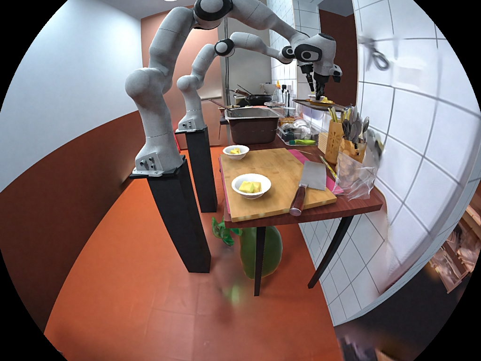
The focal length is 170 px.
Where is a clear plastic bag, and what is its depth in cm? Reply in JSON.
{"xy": [349, 168], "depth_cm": 37.6}
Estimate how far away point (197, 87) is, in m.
1.033
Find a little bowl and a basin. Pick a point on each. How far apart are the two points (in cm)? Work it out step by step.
Little bowl: pixel (249, 178), depth ≈ 45.6 cm
Basin: pixel (264, 125), depth ≈ 73.0 cm
Difference in the image plane ≈ 25.1 cm
Depth difference = 73.0 − 45.6 = 27.4 cm
Distance = √(difference in the image plane² + depth difference²) = √(25.1² + 27.4²) = 37.2 cm
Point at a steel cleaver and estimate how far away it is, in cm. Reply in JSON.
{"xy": [313, 169], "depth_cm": 53.2}
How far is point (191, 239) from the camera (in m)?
0.796
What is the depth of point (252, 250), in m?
0.716
